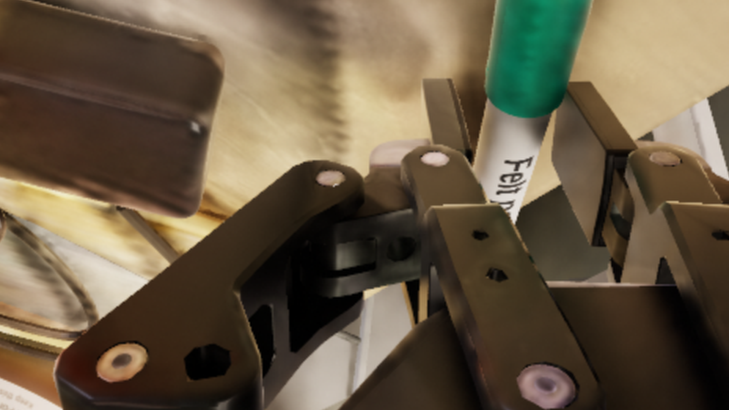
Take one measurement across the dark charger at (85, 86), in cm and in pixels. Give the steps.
Real size ≈ 4.6 cm
Endpoints: (61, 192), (102, 17)
Apparent size = √((102 - 61)² + (192 - 17)²) = 180 px
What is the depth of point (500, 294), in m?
0.085
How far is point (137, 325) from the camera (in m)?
0.088
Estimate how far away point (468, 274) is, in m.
0.089
